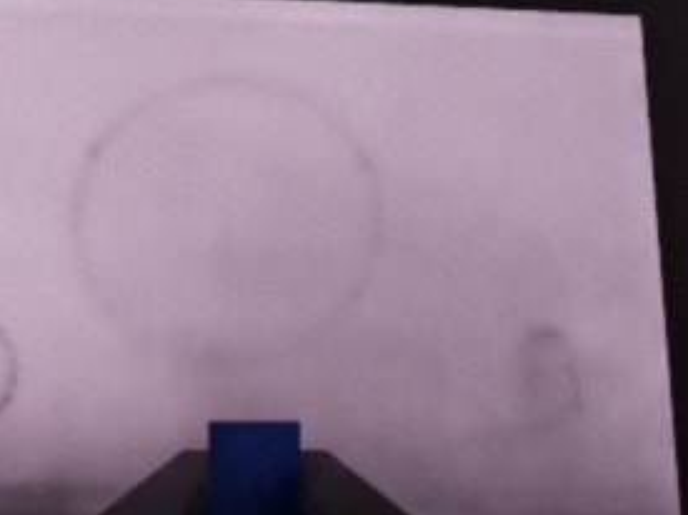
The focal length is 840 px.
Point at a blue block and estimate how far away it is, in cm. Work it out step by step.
Pixel: (253, 466)
Edges: (210, 506), (297, 506)
Span in the image = 297 - 210 = 87 px
Actual span: about 1.1 cm
Depth = focal length * actual span / span in the image = 840 * 1.1 / 87 = 10.6 cm
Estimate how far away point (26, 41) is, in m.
0.179
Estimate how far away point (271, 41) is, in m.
0.181
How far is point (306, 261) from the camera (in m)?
0.170
